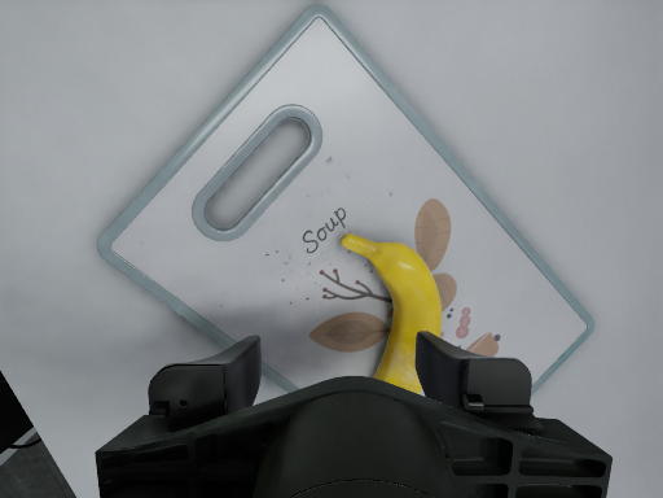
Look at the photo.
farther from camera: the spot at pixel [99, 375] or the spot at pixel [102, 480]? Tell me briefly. The farther one is the spot at pixel [99, 375].
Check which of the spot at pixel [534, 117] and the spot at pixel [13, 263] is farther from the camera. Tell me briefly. The spot at pixel [534, 117], by depth.
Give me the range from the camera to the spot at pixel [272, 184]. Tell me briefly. Roughly 27.8 centimeters from the viewpoint.
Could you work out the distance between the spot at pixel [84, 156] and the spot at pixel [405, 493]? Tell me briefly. It's about 27.4 centimeters.
